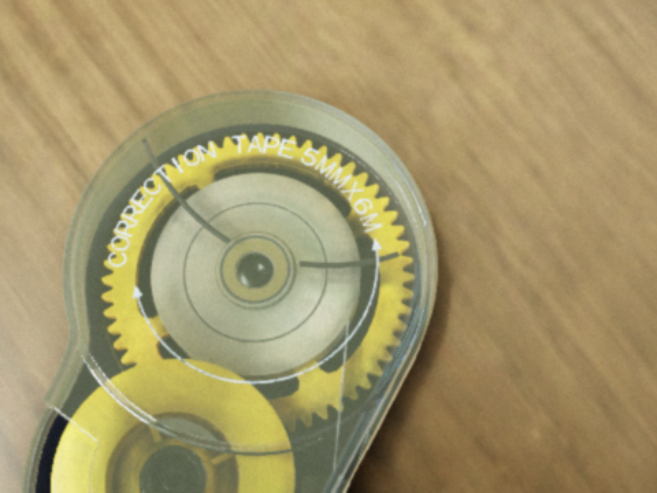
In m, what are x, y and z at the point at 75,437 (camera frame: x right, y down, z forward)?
(-0.030, 0.023, 0.124)

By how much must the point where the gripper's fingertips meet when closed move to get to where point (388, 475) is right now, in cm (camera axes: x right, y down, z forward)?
(1.8, 1.3, 5.4)

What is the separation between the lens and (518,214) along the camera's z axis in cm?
14.5

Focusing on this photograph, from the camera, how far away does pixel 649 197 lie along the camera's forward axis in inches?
5.72

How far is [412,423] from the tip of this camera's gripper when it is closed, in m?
0.060

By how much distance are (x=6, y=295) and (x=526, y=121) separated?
78 mm

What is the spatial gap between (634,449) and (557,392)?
0.012m

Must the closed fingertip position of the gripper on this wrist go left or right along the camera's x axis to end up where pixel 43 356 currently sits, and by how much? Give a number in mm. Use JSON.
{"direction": "left", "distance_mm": 29}

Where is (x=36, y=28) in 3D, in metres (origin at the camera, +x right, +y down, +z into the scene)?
(-0.044, -0.033, 0.154)

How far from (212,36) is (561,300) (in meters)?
0.064

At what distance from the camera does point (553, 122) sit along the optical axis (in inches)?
5.86

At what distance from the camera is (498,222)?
0.145 meters

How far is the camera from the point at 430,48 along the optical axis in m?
0.152

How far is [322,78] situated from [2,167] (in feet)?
0.157

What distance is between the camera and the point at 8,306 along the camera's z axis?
142mm

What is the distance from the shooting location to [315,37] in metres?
0.153

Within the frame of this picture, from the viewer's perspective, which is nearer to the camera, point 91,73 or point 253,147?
point 253,147

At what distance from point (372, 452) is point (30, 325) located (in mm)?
50

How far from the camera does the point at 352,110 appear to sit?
15.0cm

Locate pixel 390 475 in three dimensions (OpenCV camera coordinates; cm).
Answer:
(0.8, 3.0, 13.5)

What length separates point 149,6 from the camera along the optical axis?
15.5 cm

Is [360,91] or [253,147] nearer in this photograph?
[253,147]
